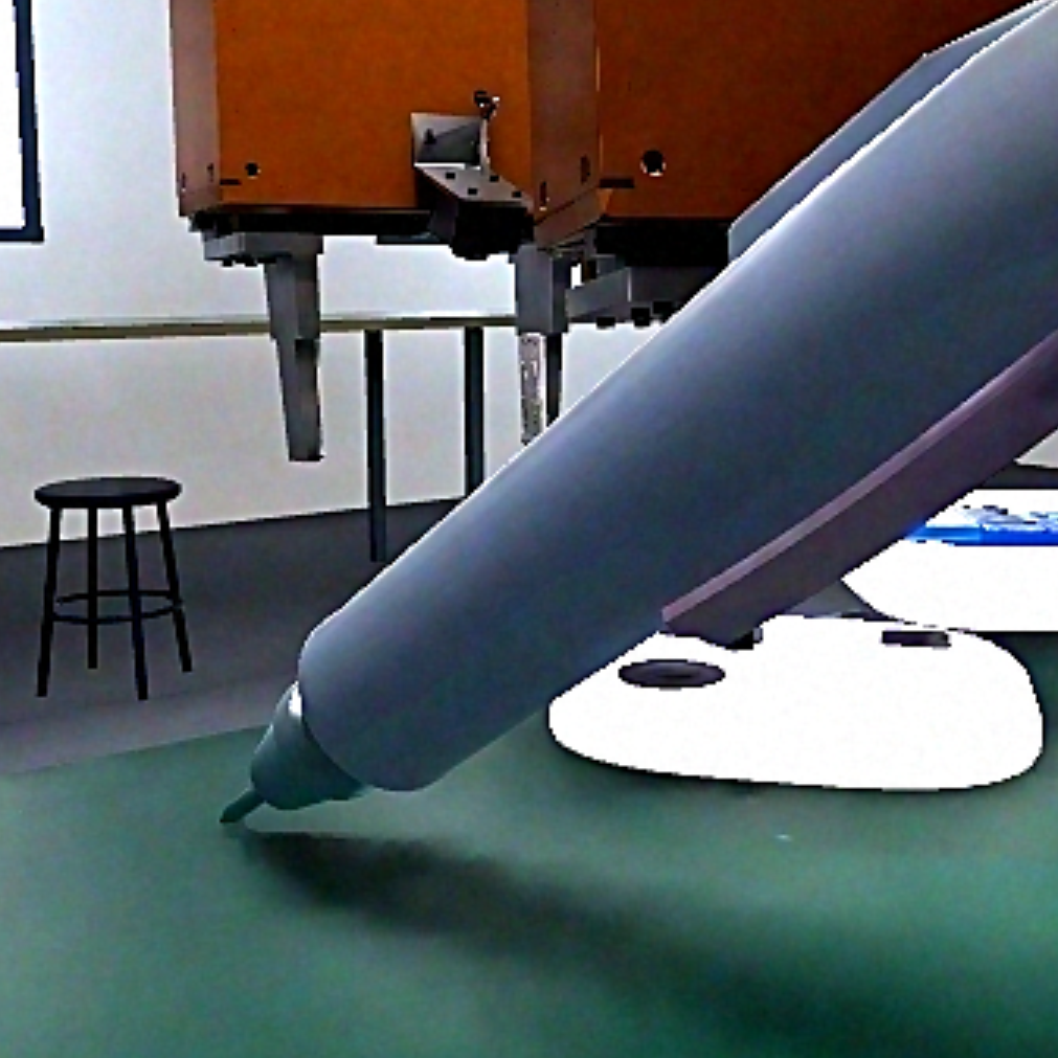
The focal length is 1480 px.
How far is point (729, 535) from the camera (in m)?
0.19
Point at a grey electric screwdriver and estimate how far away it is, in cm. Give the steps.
Location: (890, 356)
Edges: (713, 283), (892, 546)
Span in pixels = sqrt((892 - 713)**2 + (546 - 283)**2) = 318 px
True span ~ 4.0 cm
Distance from the camera = focal length * true span / span in pixels = 1480 * 4.0 / 318 = 18.6 cm
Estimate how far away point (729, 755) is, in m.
0.30
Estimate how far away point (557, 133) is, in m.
0.29
